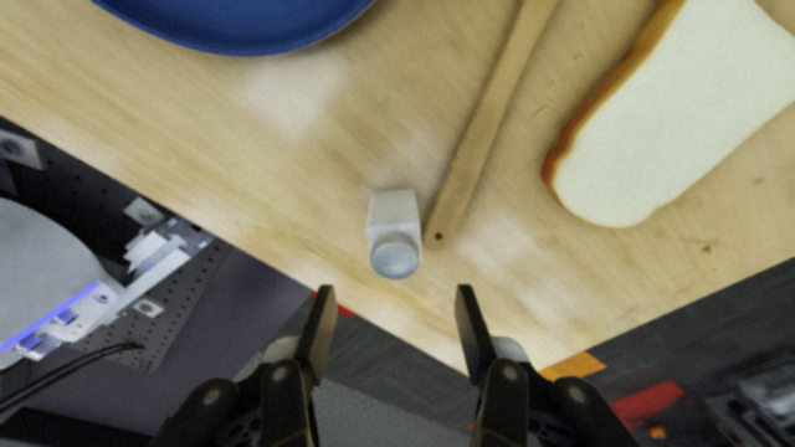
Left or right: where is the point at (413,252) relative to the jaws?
I'd say right.
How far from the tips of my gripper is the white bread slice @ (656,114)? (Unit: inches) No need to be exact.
Approximately 8 inches.
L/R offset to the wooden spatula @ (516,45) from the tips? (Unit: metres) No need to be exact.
Should be 0.07 metres right.
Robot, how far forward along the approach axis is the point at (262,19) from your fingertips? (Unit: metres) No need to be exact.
That'd be 0.09 metres.
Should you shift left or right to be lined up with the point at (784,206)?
Pretty sure it's right.
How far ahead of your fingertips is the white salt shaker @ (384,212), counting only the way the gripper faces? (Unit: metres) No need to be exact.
Something like 0.05 metres.
